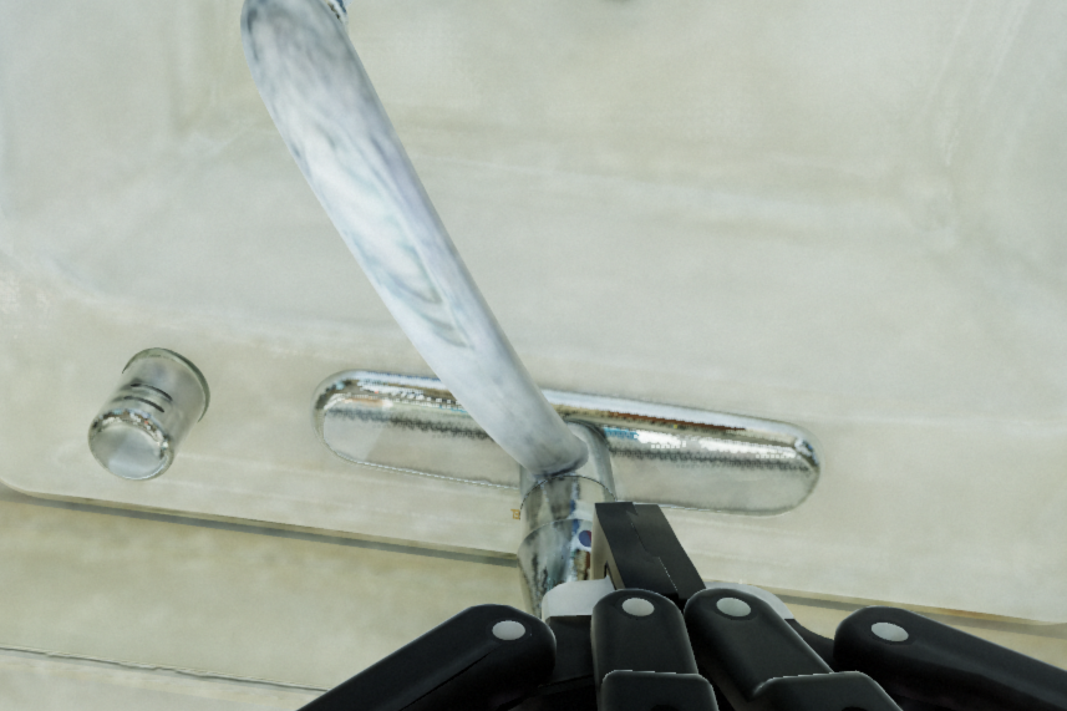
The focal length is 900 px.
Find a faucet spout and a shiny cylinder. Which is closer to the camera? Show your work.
Faucet spout: at (476, 356), depth ≈ 29.4 cm
Shiny cylinder: at (155, 402), depth ≈ 41.4 cm
Depths: 29.4 < 41.4
Answer: faucet spout
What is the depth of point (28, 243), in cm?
42.2
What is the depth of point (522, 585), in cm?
36.9
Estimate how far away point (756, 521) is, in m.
0.475
